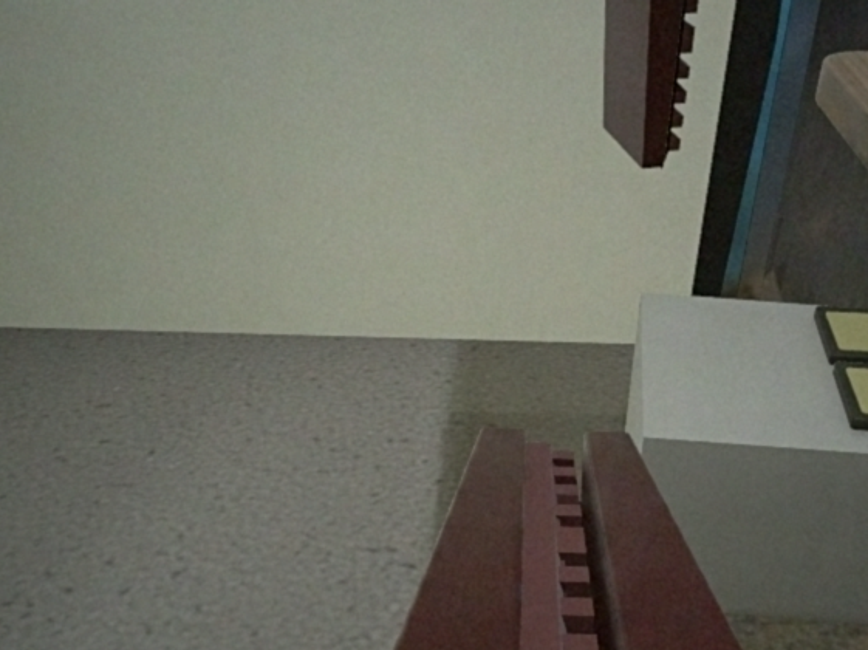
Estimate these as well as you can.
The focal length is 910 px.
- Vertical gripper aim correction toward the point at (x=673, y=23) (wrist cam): Up
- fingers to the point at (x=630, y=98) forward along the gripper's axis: 9.4 centimeters
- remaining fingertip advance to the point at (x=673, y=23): 8.3 centimeters
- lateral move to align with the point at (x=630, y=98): Right: 1.5 centimeters
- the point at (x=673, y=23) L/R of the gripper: Right
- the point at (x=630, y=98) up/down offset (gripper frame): Up: 4.2 centimeters
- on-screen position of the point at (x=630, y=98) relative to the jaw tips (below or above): Above
